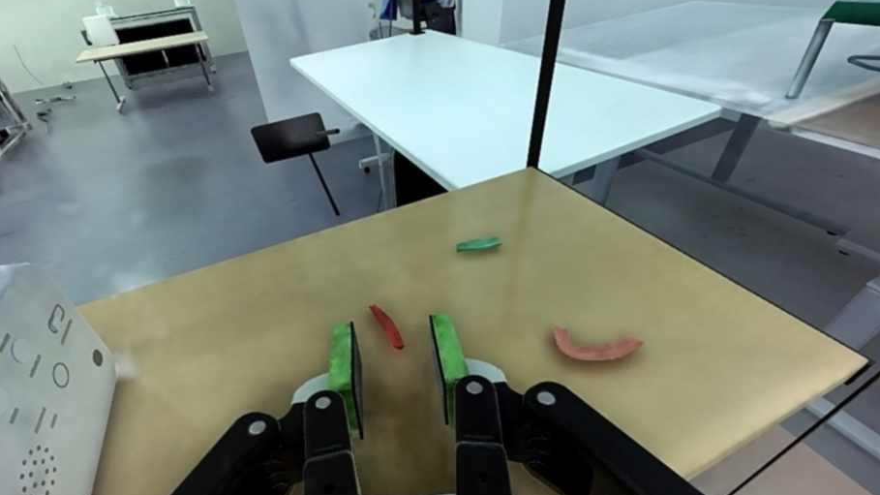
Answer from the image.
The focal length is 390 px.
How far left or right should I steer the arm to line up with pixel (708, 473)? I need it in inches.
right by 8.7in
Find the gripper displacement, left-right and up-down in the camera view, that aligns it with pixel (500, 185). I need it in inches.
right by 3.2in, up by 1.0in
What's the range from the camera to pixel (500, 185)? I need it in inches.
10.8in
need to line the fingers up with pixel (455, 289), which way, left or right?
right
vertical distance from gripper axis to pixel (708, 473) (gripper frame)? I need it in inches.
down by 6.0in
After going 1in forward, am I still short of pixel (455, 289)? Answer yes or no.
yes
How far to go forward till I'm level with pixel (708, 473)? I need it in inches.
1.5in
